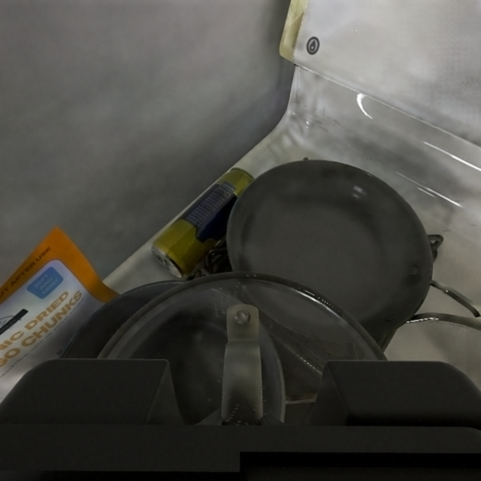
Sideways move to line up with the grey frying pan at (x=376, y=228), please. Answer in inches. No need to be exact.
Just about 6 inches to the right.

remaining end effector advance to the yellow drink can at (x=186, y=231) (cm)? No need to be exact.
Roughly 24 centimetres.

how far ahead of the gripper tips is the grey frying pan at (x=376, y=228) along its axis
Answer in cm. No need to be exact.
25 centimetres or so.

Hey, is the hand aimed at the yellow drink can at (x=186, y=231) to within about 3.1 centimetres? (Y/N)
N

